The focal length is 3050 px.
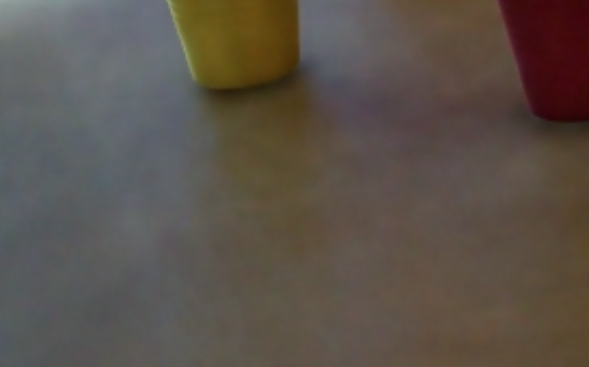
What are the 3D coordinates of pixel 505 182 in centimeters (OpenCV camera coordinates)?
(8.9, 0.0, 128.7)

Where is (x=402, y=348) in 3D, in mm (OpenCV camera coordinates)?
(40, 62, 1145)

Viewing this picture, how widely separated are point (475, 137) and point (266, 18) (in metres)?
0.145

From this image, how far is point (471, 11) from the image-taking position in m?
1.508

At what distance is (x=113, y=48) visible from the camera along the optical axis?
154.4 cm

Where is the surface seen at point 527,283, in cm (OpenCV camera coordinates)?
(9.0, 3.9, 118.3)

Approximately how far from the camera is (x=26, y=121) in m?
1.459

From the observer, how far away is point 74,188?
136.2cm

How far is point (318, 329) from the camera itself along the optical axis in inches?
46.23

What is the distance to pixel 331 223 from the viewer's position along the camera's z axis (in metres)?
1.275

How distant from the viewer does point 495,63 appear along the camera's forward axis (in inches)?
56.30

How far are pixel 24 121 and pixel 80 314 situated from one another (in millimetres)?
250

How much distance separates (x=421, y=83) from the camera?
142.1cm

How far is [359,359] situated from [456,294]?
0.062m

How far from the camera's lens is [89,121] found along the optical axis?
56.85 inches
